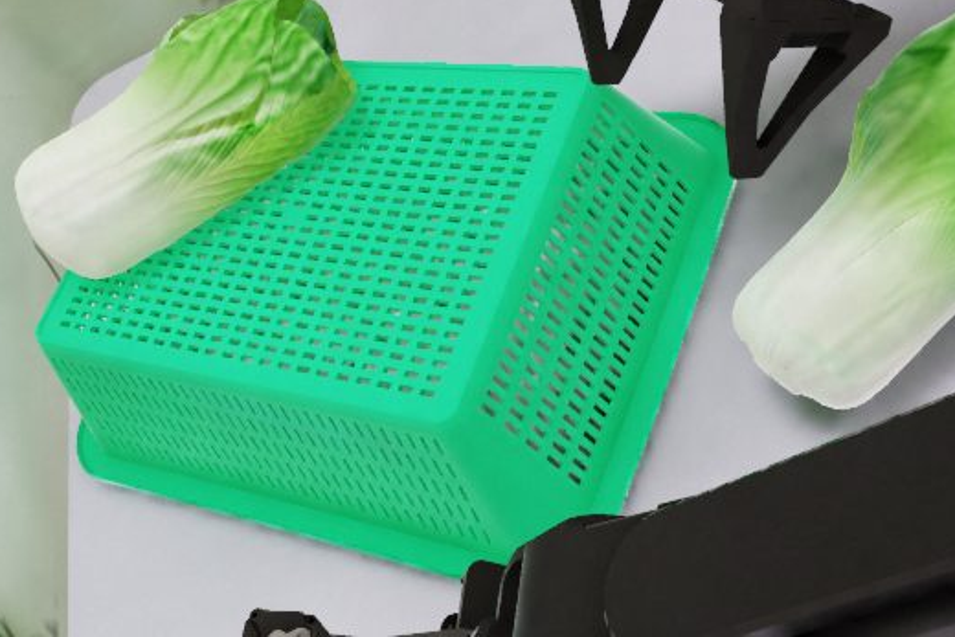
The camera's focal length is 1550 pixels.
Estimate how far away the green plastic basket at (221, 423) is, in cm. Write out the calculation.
Physical size ≈ 24.8 cm
Opposite edges: (308, 537), (439, 62)
Size in the image = sqrt((439 - 308)^2 + (537 - 62)^2) = 493 px
Distance = focal length * physical size / size in the image = 1550 * 24.8 / 493 = 78.0 cm
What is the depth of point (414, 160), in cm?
75.7
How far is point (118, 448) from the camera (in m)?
0.870
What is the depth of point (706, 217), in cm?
76.9
